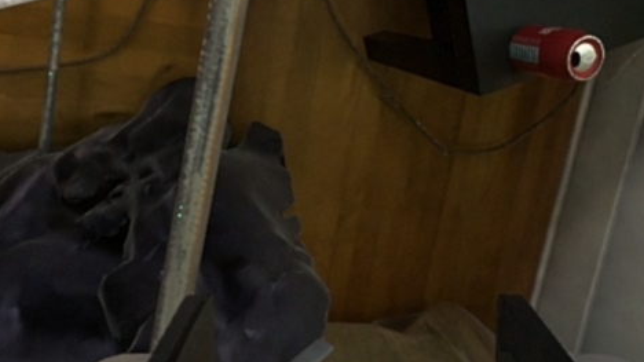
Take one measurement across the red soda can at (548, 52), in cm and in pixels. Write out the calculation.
Real span ≈ 12.2 cm
Opposite edges: (509, 48), (602, 58)
Apparent span = √((602 − 509)² + (58 − 48)²) = 94 px
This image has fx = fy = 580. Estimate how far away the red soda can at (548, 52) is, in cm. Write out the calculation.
Depth = focal length × real span ÷ apparent span = 580 × 12.2 ÷ 94 = 75.3 cm
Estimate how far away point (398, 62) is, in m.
1.06
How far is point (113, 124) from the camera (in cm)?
105.7
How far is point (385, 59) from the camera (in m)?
1.12
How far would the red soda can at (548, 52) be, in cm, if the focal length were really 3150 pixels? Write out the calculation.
Depth = focal length × real span ÷ apparent span = 3150 × 12.2 ÷ 94 = 408.8 cm
